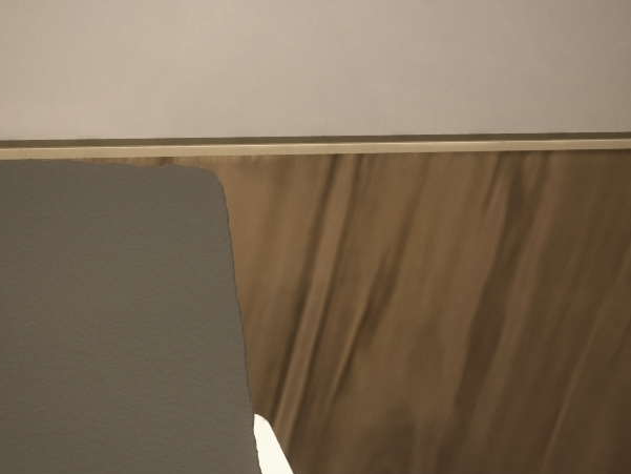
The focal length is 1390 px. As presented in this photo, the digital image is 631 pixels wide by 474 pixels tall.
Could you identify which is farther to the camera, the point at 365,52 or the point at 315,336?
the point at 315,336

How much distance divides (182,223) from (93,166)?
2.5cm

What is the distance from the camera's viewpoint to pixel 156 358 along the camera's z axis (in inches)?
9.56

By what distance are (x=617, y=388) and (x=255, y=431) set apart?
54.2 centimetres

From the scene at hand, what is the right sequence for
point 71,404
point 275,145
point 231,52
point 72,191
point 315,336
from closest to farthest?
point 71,404 < point 72,191 < point 231,52 < point 275,145 < point 315,336

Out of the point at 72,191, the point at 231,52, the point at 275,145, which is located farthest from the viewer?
the point at 275,145

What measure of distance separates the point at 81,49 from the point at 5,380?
39.4cm

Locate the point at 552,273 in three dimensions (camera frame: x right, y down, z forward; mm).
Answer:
(134, 21, 788)

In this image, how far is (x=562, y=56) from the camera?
683mm

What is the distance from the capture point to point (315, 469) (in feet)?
2.79

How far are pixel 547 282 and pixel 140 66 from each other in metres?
0.29

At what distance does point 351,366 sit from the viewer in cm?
79.6

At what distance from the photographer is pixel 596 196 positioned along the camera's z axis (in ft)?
2.48

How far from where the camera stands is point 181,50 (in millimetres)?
624

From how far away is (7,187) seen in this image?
277 mm

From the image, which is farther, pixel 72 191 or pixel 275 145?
pixel 275 145

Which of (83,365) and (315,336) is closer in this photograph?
(83,365)

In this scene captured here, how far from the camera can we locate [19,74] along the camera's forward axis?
2.000ft

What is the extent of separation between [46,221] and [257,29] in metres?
0.37

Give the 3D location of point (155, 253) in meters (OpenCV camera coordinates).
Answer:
(-0.031, 0.003, 0.267)

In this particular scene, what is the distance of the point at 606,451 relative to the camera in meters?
0.92

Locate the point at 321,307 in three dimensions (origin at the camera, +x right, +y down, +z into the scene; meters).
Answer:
(0.003, 0.038, 0.758)

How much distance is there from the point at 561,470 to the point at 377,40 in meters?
0.39
